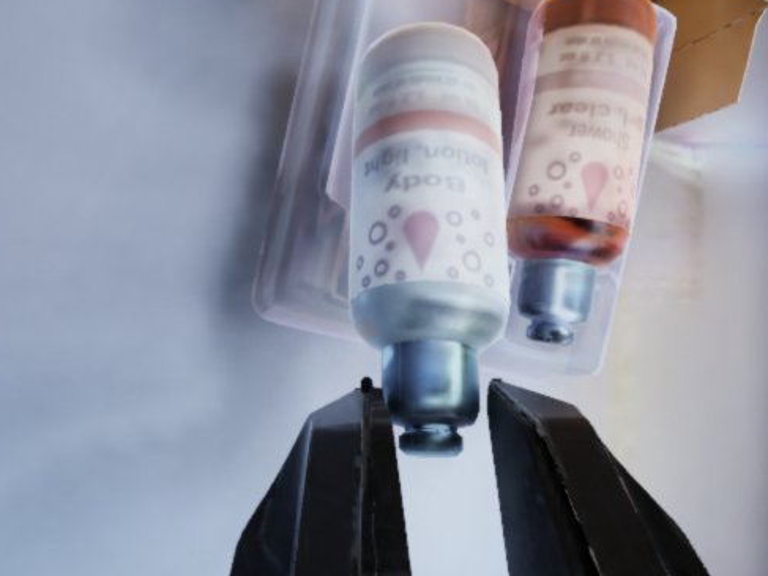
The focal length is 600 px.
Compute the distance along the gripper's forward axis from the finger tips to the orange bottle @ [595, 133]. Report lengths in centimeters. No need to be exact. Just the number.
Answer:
4
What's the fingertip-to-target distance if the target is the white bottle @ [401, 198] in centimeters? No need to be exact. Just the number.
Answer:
3
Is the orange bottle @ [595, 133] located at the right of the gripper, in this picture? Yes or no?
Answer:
yes
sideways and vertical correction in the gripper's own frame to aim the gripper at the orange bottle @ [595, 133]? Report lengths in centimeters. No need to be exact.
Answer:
right: 4 / up: 4
